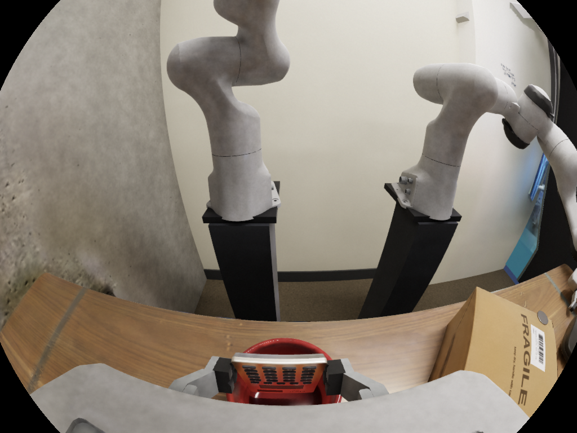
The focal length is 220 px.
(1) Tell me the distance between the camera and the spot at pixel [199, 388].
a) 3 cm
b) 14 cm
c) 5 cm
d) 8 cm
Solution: d
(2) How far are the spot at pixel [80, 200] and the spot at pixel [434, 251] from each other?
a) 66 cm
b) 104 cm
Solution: b
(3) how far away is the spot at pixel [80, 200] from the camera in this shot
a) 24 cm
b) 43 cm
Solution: b
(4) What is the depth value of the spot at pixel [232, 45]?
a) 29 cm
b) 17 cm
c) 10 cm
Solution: a
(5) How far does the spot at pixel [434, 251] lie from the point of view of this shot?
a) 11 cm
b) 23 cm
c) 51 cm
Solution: c
